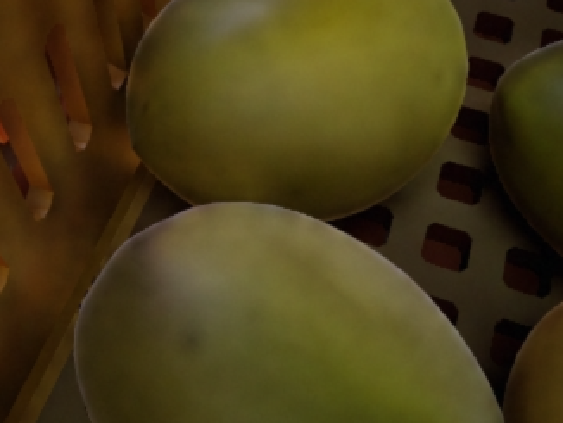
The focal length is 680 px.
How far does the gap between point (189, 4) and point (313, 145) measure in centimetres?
3.8

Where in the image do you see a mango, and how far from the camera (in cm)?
[308, 410], 9.0 cm

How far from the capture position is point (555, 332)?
0.111 m

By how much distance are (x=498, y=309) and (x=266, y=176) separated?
0.064 m

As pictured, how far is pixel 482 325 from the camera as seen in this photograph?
15.0 centimetres

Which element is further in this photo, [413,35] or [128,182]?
[128,182]

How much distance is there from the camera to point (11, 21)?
9.0 centimetres

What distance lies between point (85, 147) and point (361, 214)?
2.82 inches

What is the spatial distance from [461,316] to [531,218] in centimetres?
2.6

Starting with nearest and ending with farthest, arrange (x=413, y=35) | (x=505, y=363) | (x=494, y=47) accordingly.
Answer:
1. (x=413, y=35)
2. (x=505, y=363)
3. (x=494, y=47)

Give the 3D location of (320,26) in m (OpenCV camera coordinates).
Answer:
(0.007, -0.033, 0.120)

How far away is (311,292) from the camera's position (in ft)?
0.323

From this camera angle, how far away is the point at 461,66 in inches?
5.41

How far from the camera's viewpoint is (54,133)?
113 millimetres

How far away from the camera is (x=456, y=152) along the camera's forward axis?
0.172 meters

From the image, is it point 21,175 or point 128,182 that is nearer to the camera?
point 21,175

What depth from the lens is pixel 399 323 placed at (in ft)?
0.334

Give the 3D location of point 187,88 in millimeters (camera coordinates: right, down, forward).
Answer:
(-17, -22, 122)
